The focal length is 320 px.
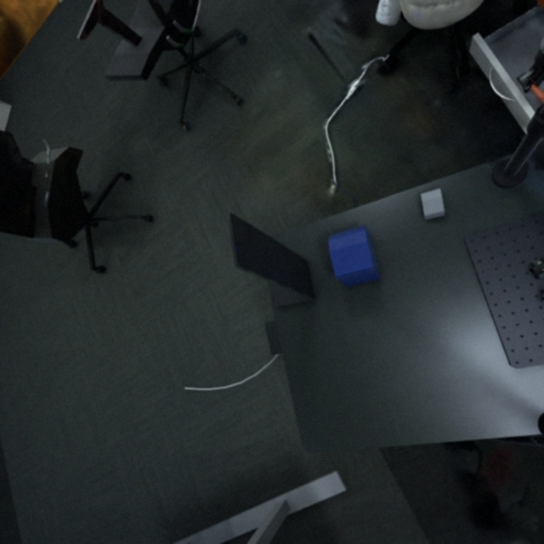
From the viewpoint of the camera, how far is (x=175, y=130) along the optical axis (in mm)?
2244

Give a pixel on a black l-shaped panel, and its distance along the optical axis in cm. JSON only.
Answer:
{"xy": [291, 270], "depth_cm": 76.4}

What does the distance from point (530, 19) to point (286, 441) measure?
77.58 inches

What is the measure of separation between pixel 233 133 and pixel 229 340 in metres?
1.280

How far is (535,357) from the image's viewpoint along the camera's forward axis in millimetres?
682

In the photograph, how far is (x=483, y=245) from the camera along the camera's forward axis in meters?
0.740

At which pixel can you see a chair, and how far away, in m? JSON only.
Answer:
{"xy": [170, 27], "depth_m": 1.616}

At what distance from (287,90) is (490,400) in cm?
185.6

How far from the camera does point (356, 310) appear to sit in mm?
846

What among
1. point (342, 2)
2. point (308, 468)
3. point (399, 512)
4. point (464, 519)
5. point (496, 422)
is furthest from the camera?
point (342, 2)

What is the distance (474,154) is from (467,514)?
5.140 feet

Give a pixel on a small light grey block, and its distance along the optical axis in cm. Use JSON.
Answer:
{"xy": [433, 201], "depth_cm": 77.4}

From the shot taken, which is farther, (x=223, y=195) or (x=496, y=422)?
(x=223, y=195)

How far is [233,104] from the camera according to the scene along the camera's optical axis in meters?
2.069

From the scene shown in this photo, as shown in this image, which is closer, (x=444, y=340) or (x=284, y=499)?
(x=444, y=340)

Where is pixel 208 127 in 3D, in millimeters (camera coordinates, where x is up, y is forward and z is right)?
(951, 2130, -416)

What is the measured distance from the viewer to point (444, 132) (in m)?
1.552

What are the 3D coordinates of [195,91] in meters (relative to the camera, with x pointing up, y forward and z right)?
(1.230, 2.209, -0.524)

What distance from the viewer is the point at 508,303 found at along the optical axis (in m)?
0.710

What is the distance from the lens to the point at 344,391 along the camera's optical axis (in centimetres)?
83.6

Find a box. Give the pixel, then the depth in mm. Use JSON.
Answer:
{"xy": [356, 251], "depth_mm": 736}
